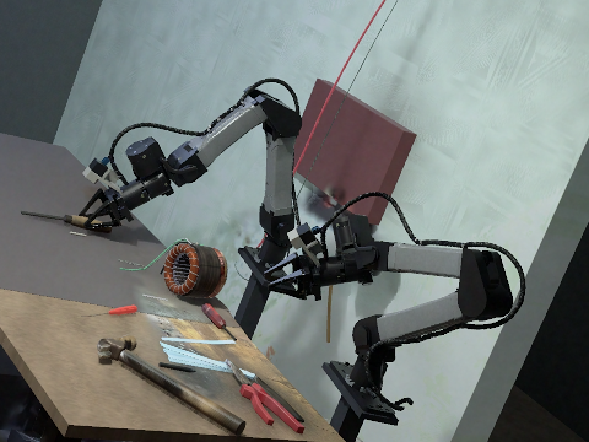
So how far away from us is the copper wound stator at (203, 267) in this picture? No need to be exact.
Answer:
2.6 m
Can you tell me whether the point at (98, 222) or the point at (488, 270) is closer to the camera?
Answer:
The point at (488, 270)
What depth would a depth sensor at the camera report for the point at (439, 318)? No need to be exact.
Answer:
2.4 m
